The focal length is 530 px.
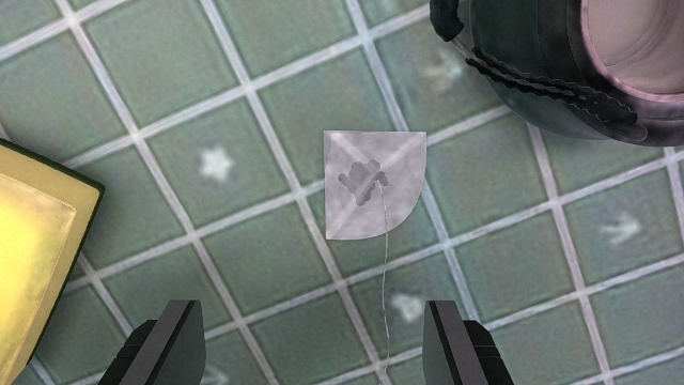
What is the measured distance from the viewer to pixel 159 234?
0.230 m

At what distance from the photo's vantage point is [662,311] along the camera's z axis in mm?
243

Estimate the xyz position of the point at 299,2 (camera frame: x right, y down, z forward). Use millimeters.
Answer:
(-16, -71, 199)

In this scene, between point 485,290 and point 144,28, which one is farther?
point 485,290

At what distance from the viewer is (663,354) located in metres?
0.251

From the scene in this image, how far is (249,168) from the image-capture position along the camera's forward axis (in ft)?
0.722

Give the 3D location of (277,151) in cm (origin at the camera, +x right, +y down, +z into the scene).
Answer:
(-2.6, -1.7, 21.8)

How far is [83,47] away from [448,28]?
14.4cm

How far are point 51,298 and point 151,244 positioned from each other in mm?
45

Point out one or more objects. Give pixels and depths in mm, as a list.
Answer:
- tea bag [351, 202]: 212 mm

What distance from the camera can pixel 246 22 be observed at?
0.201 m

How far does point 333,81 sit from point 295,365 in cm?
13.3

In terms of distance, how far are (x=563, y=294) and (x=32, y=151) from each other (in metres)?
0.235

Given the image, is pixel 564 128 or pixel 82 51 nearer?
pixel 564 128

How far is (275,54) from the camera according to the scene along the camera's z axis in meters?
0.205

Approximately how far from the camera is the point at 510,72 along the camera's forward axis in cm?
14.2

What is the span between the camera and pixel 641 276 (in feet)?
0.779
